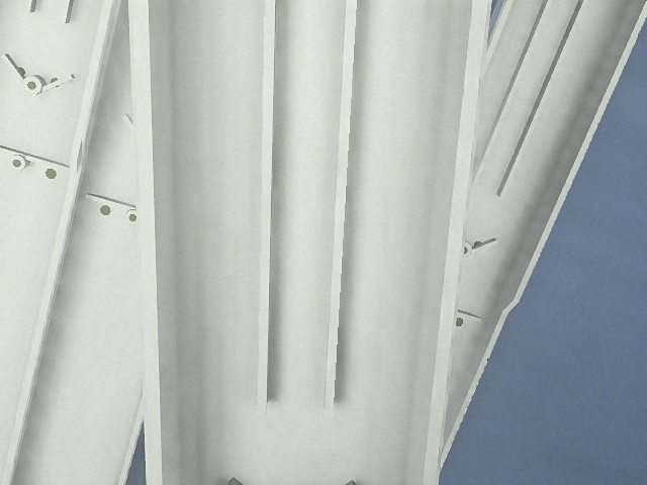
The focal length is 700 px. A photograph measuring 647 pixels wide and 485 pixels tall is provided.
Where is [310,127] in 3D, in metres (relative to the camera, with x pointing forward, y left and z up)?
(0.066, 0.001, 0.011)

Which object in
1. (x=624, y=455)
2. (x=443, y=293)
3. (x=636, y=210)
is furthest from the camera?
(x=624, y=455)

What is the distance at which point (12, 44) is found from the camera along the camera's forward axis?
0.144m

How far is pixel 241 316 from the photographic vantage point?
7.2cm

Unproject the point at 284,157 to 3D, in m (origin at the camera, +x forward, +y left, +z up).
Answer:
(0.067, 0.004, 0.008)

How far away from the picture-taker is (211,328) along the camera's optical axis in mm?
72

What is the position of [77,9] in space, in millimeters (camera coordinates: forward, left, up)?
(142, 50, 47)

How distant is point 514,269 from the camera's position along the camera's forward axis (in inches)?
6.27

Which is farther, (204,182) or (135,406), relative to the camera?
(135,406)

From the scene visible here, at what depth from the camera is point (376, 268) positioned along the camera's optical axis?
7.1 centimetres

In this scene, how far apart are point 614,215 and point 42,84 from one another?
0.130 meters

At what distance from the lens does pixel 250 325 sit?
0.073 m

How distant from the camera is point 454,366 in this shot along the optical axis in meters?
0.171

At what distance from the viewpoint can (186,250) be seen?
6.8cm

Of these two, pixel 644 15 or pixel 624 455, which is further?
pixel 624 455

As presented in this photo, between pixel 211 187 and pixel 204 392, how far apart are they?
2.2 centimetres

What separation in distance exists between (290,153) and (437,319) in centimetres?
2.1

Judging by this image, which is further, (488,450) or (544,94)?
(488,450)

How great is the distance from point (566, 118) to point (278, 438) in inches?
4.19

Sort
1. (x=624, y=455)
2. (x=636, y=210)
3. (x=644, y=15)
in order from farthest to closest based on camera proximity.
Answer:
(x=624, y=455)
(x=636, y=210)
(x=644, y=15)

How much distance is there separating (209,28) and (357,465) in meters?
0.049

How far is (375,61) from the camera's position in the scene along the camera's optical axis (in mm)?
64

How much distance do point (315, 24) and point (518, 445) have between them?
14.7 cm
